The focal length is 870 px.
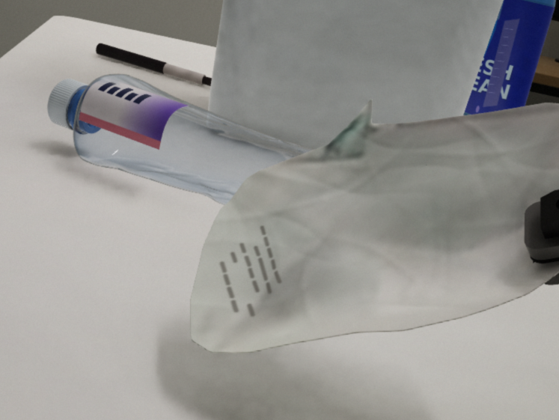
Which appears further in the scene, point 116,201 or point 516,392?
point 116,201

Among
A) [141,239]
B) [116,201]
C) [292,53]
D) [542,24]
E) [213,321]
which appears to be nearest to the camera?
[213,321]

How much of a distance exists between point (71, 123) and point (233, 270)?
24.9 centimetres

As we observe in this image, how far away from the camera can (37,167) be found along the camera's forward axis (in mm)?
504

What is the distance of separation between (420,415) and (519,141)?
108 mm

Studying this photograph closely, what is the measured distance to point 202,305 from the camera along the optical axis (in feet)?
1.009

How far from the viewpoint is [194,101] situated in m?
0.786

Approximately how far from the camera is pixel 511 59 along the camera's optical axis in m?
0.964

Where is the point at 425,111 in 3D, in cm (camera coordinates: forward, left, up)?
(66.6, -11.2, 7.6)

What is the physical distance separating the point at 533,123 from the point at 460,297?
0.265 feet

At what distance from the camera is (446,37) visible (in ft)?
2.126

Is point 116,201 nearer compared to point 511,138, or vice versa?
point 511,138

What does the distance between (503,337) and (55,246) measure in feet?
0.703

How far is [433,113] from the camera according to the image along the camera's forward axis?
0.667 m

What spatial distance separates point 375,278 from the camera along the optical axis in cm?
30.5

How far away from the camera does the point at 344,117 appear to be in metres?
0.669

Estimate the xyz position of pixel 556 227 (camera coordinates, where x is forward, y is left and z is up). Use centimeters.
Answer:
(27.0, -8.6, -0.5)
